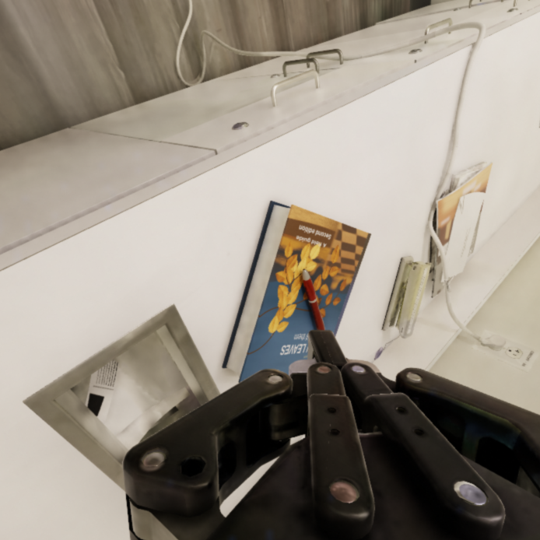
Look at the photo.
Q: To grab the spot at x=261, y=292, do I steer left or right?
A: left
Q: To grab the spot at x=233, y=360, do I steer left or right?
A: left
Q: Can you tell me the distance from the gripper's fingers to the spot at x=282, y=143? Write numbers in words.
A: three hundred fourteen millimetres
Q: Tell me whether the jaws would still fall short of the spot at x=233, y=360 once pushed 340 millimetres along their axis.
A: no
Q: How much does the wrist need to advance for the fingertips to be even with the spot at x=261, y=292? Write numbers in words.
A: two hundred seventy millimetres
